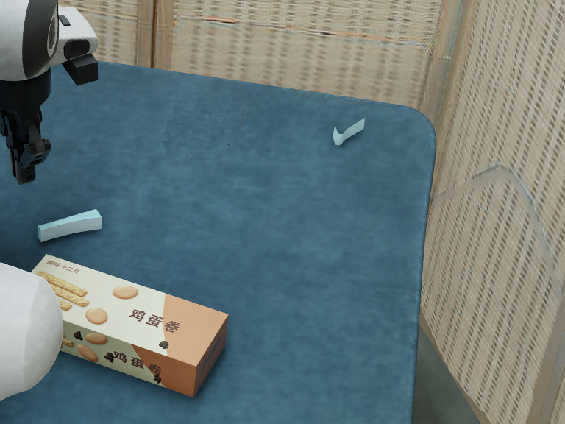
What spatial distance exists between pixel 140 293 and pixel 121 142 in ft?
1.11

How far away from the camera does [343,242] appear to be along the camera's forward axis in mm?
1903

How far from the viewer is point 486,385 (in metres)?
2.58

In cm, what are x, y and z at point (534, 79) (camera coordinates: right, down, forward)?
(36.6, -19.2, 225.2)

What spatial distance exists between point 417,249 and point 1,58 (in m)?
0.63

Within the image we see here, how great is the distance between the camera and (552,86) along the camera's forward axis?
2217 millimetres

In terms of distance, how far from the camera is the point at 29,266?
1.81 metres

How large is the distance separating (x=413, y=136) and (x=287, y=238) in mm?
282

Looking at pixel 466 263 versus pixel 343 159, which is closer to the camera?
pixel 343 159

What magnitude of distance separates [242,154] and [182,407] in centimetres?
44.9

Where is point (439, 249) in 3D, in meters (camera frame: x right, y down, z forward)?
(0.271, 0.064, 2.678)

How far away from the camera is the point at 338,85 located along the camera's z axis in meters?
2.57

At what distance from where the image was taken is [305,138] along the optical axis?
6.737 ft

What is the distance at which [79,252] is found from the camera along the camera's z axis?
1.84 meters

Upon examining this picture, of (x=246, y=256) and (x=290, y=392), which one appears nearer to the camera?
(x=290, y=392)

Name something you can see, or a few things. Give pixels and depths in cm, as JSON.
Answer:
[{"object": "thin paper strip", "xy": [337, 137], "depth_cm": 204.1}]

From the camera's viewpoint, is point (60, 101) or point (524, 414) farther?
point (524, 414)

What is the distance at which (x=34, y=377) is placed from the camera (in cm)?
123.9
